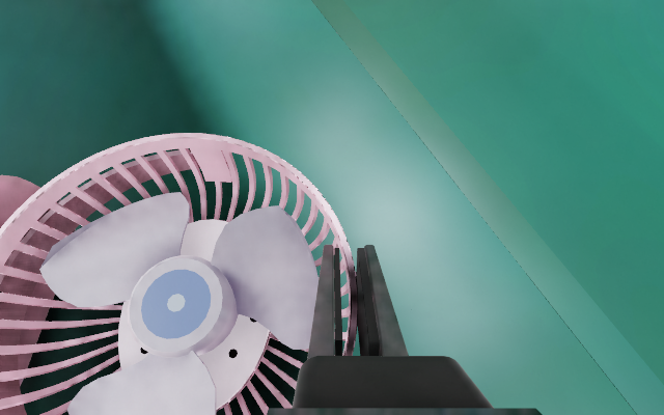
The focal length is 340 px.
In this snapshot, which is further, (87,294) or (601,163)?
(601,163)

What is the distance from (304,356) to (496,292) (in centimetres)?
12.1

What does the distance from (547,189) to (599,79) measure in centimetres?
11.5

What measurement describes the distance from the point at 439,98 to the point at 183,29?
0.22 metres

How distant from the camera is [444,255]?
0.22 meters

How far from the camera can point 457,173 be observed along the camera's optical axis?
0.784 ft

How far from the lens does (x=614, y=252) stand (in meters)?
0.22

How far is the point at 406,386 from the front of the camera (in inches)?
1.64

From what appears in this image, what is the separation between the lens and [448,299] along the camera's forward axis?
0.681 ft

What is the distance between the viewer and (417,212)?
228 mm

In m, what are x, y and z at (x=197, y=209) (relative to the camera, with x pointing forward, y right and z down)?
(0.228, -0.089, 0.001)

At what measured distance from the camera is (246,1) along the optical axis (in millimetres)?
302

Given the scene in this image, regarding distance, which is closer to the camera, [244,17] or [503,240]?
[503,240]

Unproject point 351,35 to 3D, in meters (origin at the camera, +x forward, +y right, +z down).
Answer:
(0.287, 0.016, -0.143)

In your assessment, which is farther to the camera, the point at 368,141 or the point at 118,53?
the point at 118,53

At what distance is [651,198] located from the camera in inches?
9.17

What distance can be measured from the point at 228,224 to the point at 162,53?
0.20m
